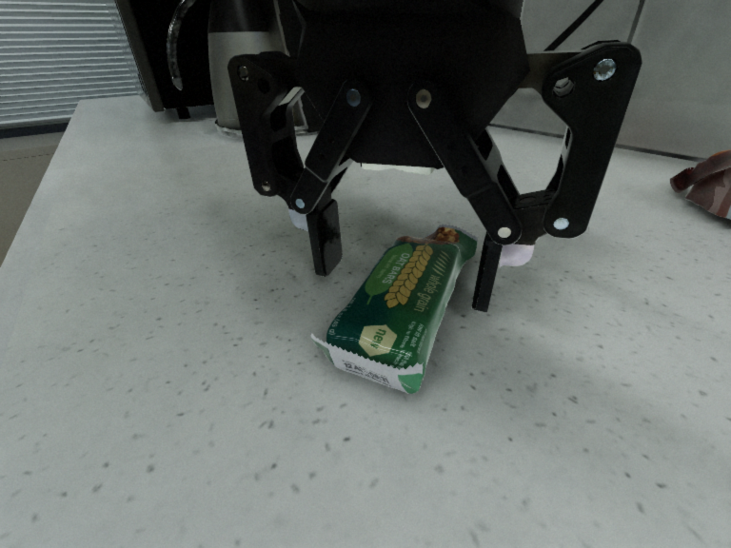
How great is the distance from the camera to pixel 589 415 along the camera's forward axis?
12.9 cm

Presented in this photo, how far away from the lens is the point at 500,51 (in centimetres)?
10.4

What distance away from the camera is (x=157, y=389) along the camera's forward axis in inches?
5.69

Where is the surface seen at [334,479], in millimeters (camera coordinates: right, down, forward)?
(-10, 67, 112)

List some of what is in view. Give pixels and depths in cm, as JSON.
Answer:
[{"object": "green packet", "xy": [403, 283], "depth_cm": 16.2}, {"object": "black power cord", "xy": [551, 47], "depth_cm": 39.2}]

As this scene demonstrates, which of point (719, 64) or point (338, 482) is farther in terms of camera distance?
point (719, 64)

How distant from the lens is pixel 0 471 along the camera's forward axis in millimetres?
118

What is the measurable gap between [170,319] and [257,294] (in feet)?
0.15

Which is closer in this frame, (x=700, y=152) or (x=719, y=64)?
(x=719, y=64)

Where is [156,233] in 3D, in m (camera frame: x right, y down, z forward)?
(-0.165, -0.032, 0.272)

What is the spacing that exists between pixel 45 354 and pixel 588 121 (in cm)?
24.3

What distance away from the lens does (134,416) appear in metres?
0.13

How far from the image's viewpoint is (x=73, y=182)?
39.3 centimetres

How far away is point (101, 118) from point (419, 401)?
40.01 inches

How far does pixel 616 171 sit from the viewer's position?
365 millimetres

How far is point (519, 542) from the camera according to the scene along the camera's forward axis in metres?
0.10

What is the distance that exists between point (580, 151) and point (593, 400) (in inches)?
3.70

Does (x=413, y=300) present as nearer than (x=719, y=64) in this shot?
Yes
